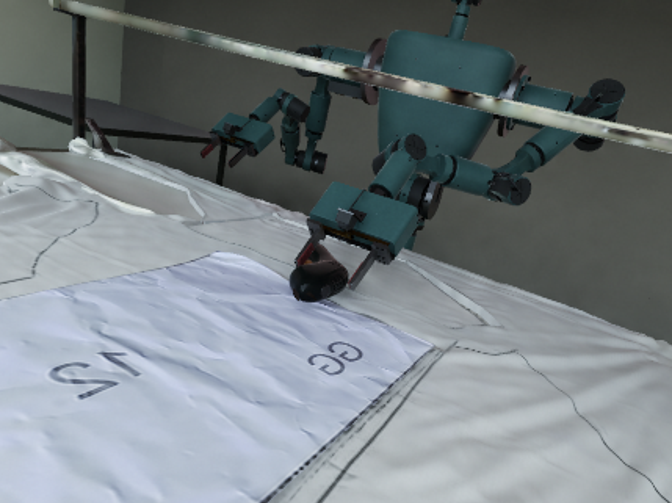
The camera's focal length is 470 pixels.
Prompt: Which one's further back, the black electric scissors at 325,268 or the point at 174,395? Reply in plain English.
Response: The black electric scissors at 325,268 is deeper.

Prompt: which is nearer, the point at 133,353 or the point at 408,115
Reply in plain English.
Response: The point at 133,353 is closest.

Prompt: How far are the point at 133,353 and the black electric scissors at 325,268 from each other? Reply in plain English.
Response: It comes to 30 cm.

